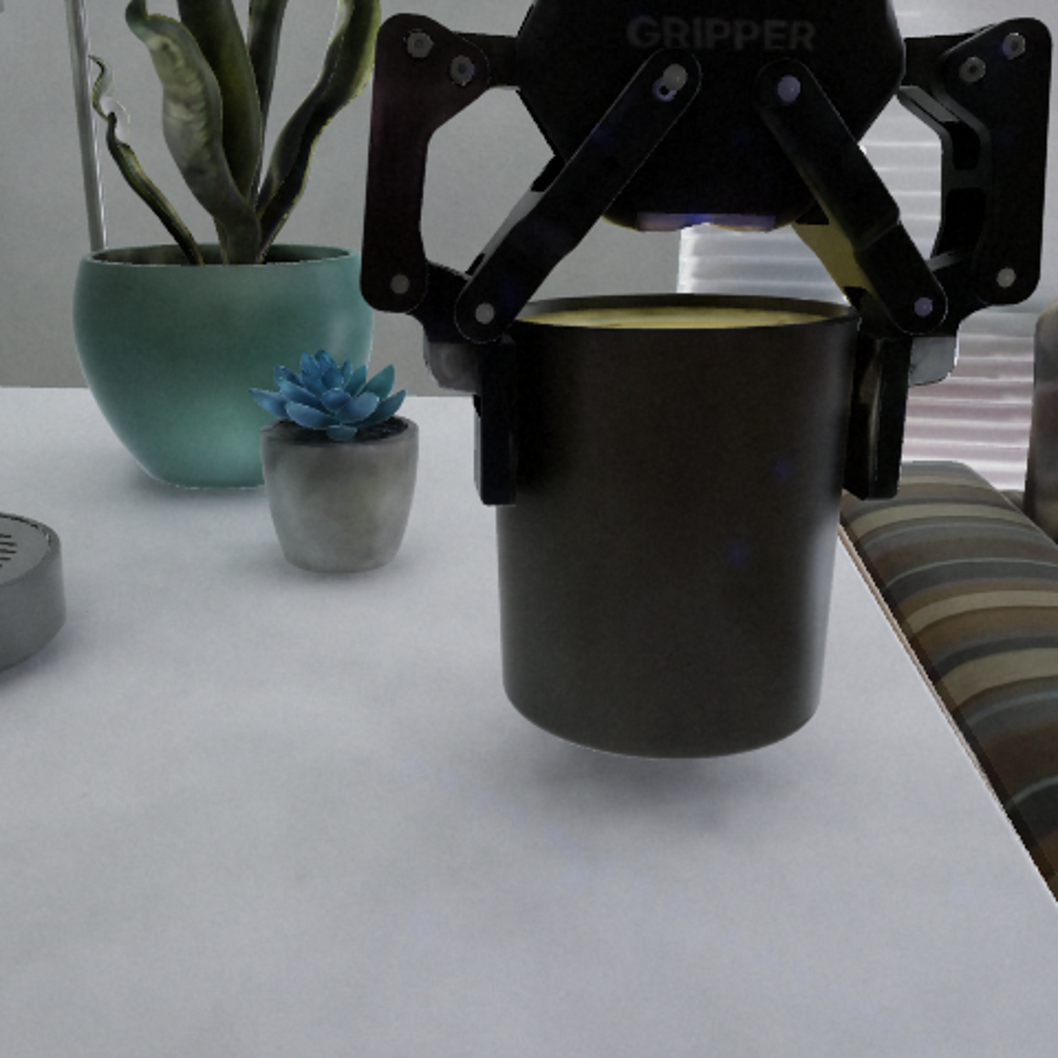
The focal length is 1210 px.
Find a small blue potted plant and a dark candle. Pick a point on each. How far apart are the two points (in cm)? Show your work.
Small blue potted plant: at (325, 505), depth: about 44.7 cm
Dark candle: at (642, 408), depth: about 26.0 cm
Offset across the image: about 9.1 cm
Depth offset = 44.7 - 26.0 = 18.7 cm
Total distance = sqrt(offset across the image^2 + depth offset^2) = sqrt(9.1^2 + 18.7^2) = 20.8 cm
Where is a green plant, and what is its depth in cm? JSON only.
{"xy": [157, 395], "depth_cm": 53.3}
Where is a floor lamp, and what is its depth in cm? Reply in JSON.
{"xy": [82, 87], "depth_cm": 83.6}
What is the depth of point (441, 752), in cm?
33.2
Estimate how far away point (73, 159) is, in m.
1.14
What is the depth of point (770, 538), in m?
0.27
